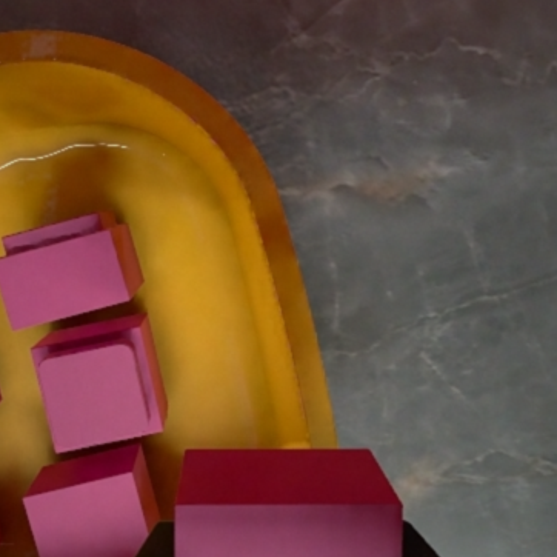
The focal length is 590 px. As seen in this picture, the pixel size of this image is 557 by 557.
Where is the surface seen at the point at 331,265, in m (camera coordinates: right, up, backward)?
(0.017, 0.004, -0.189)

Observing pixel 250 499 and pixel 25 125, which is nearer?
pixel 250 499

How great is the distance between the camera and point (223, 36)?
6.89 inches

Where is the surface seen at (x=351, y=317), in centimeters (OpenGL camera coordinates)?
(2.3, -1.3, -19.2)

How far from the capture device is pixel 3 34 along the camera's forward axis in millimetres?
108

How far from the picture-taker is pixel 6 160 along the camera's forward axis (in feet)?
0.56

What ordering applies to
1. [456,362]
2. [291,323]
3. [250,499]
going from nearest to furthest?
[250,499]
[291,323]
[456,362]

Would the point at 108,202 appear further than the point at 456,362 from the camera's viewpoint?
No

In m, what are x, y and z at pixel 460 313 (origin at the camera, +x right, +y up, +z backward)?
(0.059, -0.011, -0.196)

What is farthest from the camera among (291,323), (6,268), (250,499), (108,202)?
(108,202)

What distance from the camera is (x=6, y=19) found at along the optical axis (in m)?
0.17

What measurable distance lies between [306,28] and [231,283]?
0.267 feet

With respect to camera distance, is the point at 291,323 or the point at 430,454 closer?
the point at 291,323

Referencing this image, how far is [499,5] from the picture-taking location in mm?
183

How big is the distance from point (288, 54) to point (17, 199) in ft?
0.31

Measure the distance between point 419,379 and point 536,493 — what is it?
2.26 inches

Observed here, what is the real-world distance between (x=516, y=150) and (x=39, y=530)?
18.3cm

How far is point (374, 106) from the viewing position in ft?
0.60

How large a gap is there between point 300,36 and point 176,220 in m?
0.07

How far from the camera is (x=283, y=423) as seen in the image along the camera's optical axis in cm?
17.0

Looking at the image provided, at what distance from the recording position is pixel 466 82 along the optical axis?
18.5 centimetres

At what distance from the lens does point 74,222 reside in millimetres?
148

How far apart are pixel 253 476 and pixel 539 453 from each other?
5.89 inches
